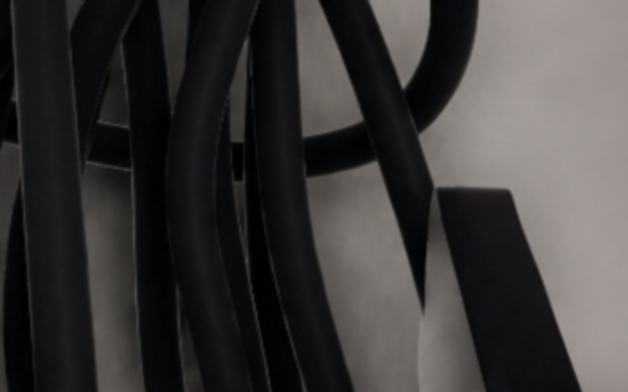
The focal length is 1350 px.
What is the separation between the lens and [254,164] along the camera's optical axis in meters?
0.131

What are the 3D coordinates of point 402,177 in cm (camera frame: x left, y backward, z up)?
(-0.8, -12.2, 0.2)

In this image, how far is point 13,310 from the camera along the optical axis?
4.69 inches

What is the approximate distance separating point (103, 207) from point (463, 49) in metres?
0.045

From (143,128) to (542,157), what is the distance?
0.046 metres

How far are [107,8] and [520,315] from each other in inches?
1.69

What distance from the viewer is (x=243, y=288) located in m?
0.125

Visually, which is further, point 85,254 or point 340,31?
point 340,31

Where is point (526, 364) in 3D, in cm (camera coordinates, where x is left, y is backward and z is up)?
(-1.5, -9.5, -1.2)

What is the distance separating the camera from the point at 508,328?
99mm

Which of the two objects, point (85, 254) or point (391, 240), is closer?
point (85, 254)

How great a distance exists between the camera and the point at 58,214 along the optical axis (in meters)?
0.094

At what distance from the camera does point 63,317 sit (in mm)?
91

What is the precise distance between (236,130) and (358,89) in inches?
1.07

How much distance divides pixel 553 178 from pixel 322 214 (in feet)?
0.084

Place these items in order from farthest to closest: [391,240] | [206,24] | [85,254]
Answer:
[391,240] > [206,24] > [85,254]

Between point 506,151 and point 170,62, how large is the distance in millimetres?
38

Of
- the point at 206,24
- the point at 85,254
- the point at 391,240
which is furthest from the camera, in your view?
the point at 391,240

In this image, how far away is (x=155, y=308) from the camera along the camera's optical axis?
13.3cm

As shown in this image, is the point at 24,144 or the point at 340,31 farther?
the point at 340,31

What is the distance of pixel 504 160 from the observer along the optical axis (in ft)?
0.487

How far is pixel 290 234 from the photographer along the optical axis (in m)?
0.119

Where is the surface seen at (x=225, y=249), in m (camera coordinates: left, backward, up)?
(0.008, -0.123, -0.005)
